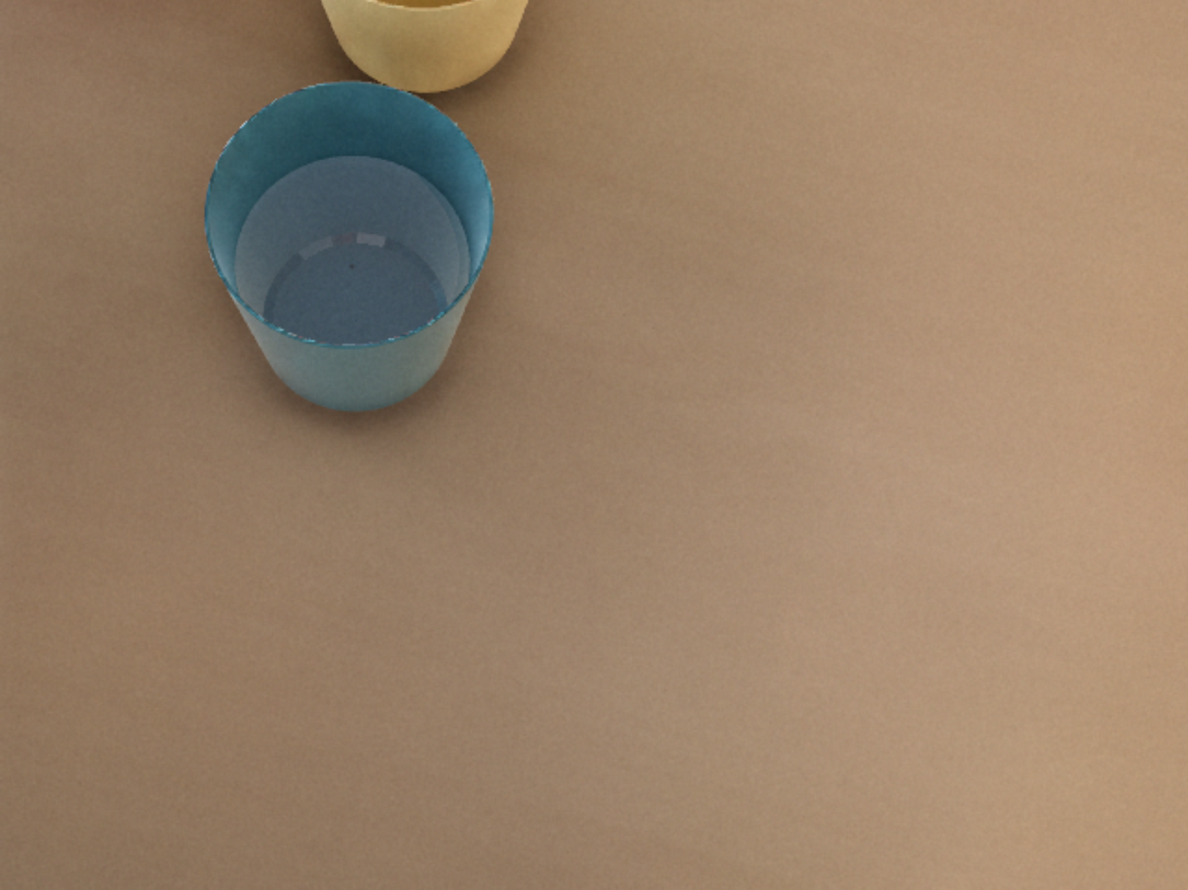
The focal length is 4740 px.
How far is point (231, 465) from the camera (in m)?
1.31
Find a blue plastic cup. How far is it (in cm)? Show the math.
Location: (331, 233)
Opposite edges: (281, 96), (437, 369)
Size in the image = √((437 − 281)² + (369 − 96)²) = 314 px
Real size ≈ 8.8 cm
Depth = focal length × real size / size in the image = 4740 × 8.8 / 314 = 132.8 cm
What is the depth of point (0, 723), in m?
1.28
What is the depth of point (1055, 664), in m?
1.30
